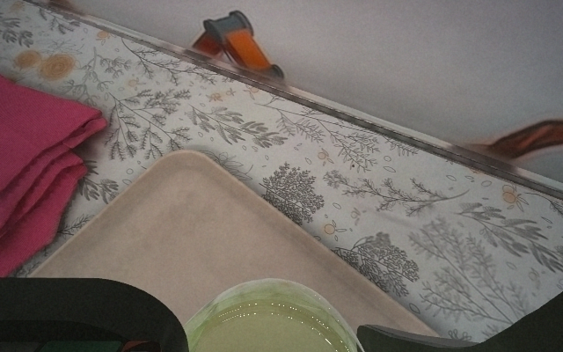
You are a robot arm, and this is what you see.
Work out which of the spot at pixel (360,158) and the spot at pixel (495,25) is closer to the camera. In the comparison between the spot at pixel (360,158) and the spot at pixel (495,25), the closer to the camera is the spot at pixel (495,25).
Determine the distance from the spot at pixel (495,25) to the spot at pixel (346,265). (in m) A straight line from the spot at pixel (495,25) to the spot at pixel (346,265) would be 0.20 m long.
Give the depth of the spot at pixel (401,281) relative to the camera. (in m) From the lens, the spot at pixel (401,281) is about 0.25 m away.
